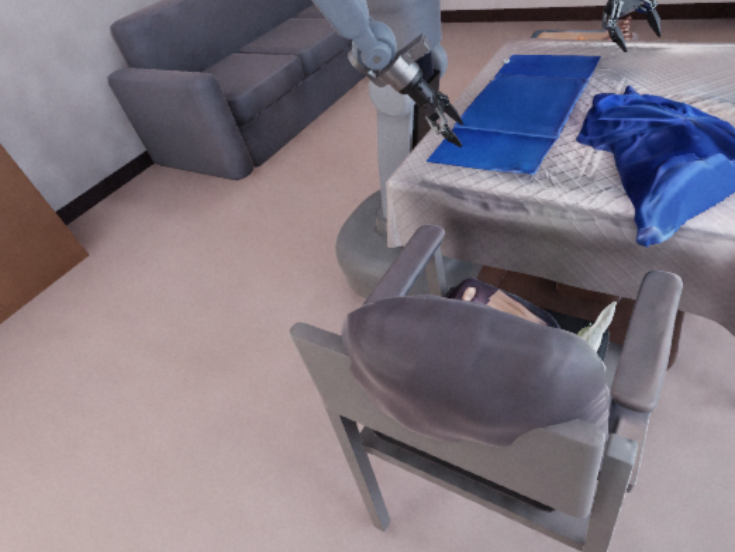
1. Depth reading at the folded blue towel at [506, 99]?
roughly 1.4 m
2. Camera-wise, the surface at [247, 249] or the black clothing at [482, 292], which is closer?
the black clothing at [482, 292]
3. Camera distance of the translucent plastic bag at [590, 334]?
roughly 1.0 m
4. What depth would a depth sensor at the camera report for the surface at [486, 141]?
roughly 1.3 m
5. what depth is the surface at [334, 318] at
roughly 2.0 m
6. camera to the surface at [335, 166] distance pls
roughly 2.8 m
7. Say which is nearer to the lens: the surface at [724, 442] or the surface at [111, 549].
the surface at [724, 442]
8. How far is the black clothing at [482, 292] to the folded blue towel at [506, 99]?
roughly 0.7 m
